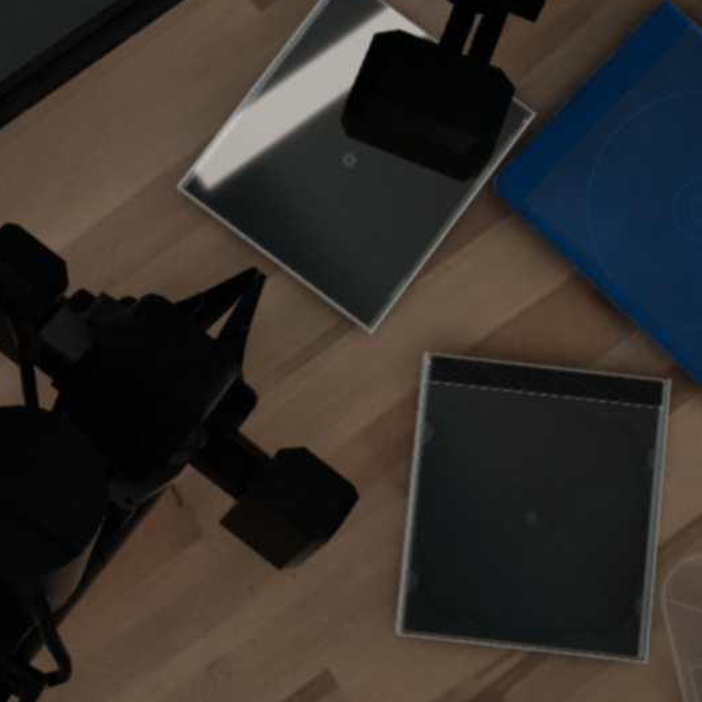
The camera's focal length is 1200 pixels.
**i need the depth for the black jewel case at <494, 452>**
Seen from the camera, the black jewel case at <494, 452> lies at a depth of 61.6 centimetres.

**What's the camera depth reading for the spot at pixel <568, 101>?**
Relative to the camera, the spot at pixel <568, 101> sits at a depth of 62.5 centimetres.

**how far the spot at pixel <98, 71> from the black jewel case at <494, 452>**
The spot at pixel <98, 71> and the black jewel case at <494, 452> sit about 28.4 centimetres from each other.

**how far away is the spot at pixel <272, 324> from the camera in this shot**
The camera is separated from the spot at pixel <272, 324> by 62.0 centimetres.

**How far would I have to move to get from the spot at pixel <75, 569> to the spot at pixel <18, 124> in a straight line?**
The direct distance between the spot at pixel <75, 569> and the spot at pixel <18, 124> works out to 31.0 centimetres.

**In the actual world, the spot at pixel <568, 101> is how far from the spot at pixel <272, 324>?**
The real-world distance between the spot at pixel <568, 101> and the spot at pixel <272, 324> is approximately 19.1 centimetres.

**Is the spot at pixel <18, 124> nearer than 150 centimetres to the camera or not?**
yes

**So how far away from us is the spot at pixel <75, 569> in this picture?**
The spot at pixel <75, 569> sits 38.4 centimetres from the camera.

